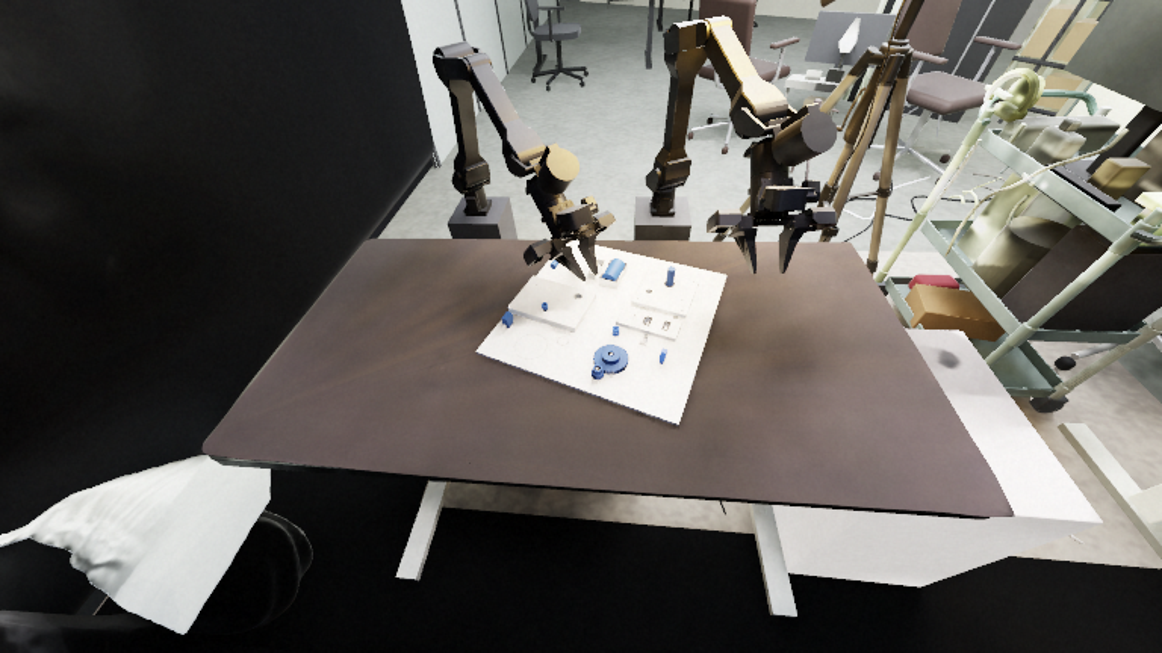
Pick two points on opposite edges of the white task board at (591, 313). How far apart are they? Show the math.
Actual size ~ 37.8 cm
Edge pixels: (520, 290), (701, 350)
Size in pixels = sqrt((701 - 520)**2 + (350 - 290)**2) = 191 px
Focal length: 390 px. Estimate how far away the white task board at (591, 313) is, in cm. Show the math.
Distance = focal length * actual size / size in pixels = 390 * 37.8 / 191 = 77.2 cm
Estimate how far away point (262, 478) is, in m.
0.983
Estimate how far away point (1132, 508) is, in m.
1.174
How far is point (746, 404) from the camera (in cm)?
63.6
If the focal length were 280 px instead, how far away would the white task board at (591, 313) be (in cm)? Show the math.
Distance = focal length * actual size / size in pixels = 280 * 37.8 / 191 = 55.4 cm
